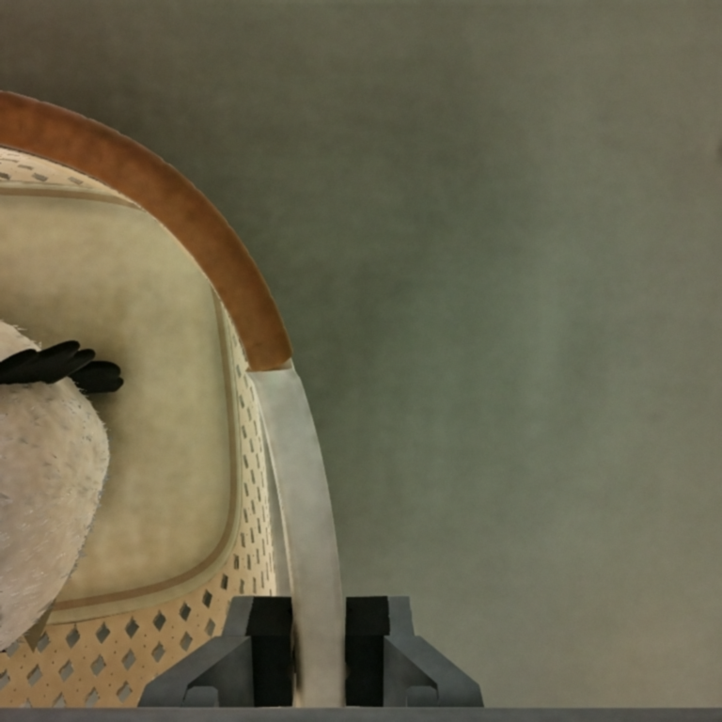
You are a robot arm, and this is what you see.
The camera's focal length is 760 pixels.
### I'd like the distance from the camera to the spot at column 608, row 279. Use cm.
Looks like 30.3 centimeters.

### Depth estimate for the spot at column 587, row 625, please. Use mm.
Approximately 348 millimeters.

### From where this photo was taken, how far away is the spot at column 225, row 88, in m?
I'd say 0.282 meters.

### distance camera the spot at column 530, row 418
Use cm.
I'd estimate 32.0 centimeters.

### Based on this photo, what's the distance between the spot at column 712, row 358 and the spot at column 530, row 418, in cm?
I get 7.8 centimeters.

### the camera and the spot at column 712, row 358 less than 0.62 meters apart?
Yes

